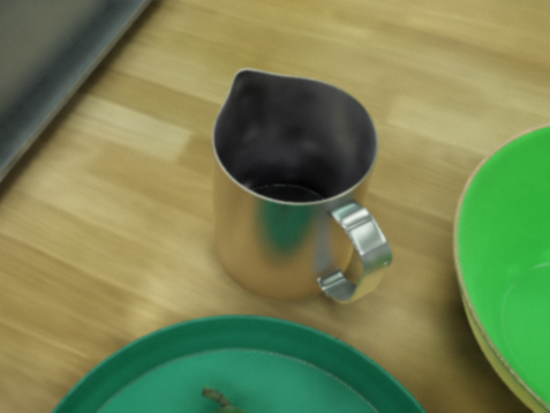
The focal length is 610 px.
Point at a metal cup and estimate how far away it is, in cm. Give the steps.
Pixel: (304, 162)
Endpoints: (302, 77), (302, 299)
Size in the image = 299 - 77 = 222 px
Real size ≈ 10.6 cm
Distance = focal length · real size / size in the image = 610 · 10.6 / 222 = 29.1 cm
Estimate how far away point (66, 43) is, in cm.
38.2
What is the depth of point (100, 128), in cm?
37.1
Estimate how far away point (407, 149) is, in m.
0.36
